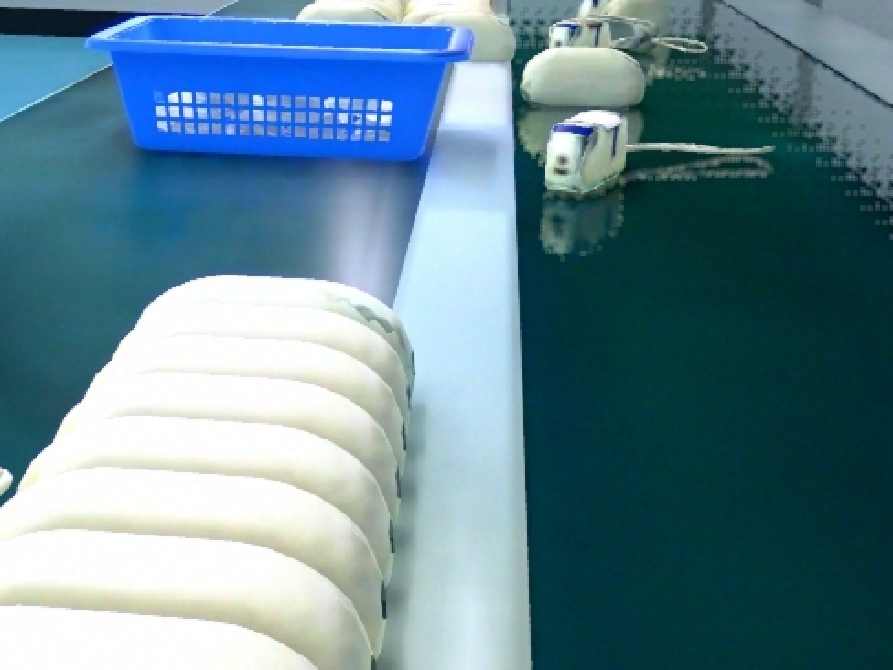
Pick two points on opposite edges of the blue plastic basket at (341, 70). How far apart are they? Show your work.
Real size ≈ 19.5 cm
Edges: (119, 82), (438, 93)
Size in pixels = √((438 - 119)² + (93 - 82)²) = 319 px
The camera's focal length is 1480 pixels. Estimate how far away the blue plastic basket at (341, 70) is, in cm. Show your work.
Depth = focal length × real size / size in pixels = 1480 × 19.5 / 319 = 90.5 cm
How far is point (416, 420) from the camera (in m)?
0.486
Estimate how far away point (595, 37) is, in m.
1.397
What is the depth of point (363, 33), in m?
1.008
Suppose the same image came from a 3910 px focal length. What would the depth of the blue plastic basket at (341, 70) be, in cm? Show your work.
Depth = focal length × real size / size in pixels = 3910 × 19.5 / 319 = 239.0 cm
